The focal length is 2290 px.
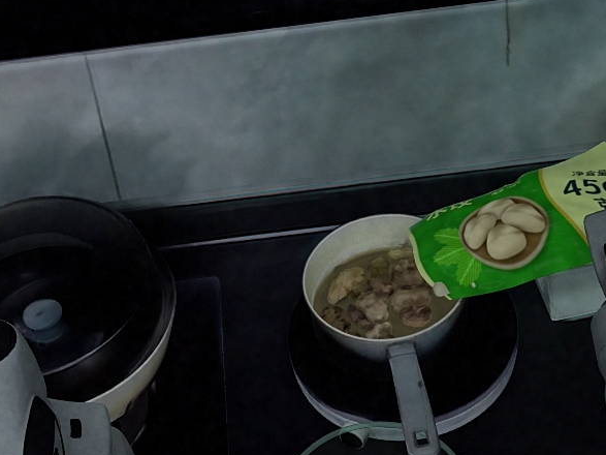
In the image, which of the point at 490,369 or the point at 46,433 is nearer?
the point at 46,433

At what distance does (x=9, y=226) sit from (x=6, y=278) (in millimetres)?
61

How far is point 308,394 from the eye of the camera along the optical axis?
260.7 centimetres

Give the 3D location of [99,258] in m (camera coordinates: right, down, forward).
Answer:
(-0.238, 0.036, 2.680)

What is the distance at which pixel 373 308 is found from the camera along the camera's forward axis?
2.584m

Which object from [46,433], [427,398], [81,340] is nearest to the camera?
[46,433]

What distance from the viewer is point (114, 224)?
8.686ft

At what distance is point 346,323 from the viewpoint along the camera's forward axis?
2.581 metres

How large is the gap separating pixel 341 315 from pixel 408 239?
0.425ft

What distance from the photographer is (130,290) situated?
2643 mm

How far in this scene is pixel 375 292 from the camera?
2603 mm

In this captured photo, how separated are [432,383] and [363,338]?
0.372 ft

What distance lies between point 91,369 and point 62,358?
4.14 inches

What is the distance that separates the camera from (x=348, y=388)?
8.454 ft

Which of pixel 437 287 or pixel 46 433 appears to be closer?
pixel 46 433

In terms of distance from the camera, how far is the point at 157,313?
2554 mm

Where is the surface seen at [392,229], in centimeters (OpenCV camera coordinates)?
(10.4, 0.2, 263.8)
